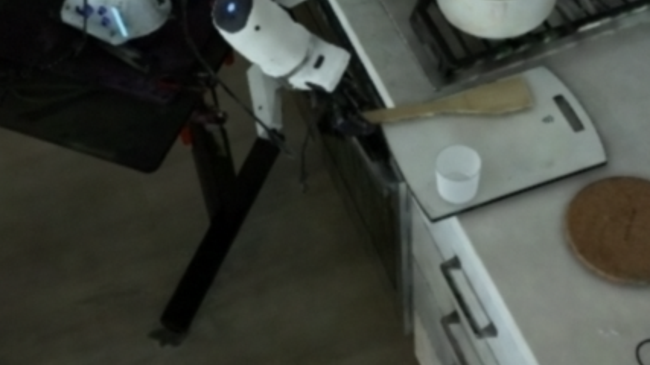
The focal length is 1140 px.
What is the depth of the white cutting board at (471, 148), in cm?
182.4
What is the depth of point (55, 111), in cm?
220.1
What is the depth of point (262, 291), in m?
2.748
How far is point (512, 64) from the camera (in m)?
1.876
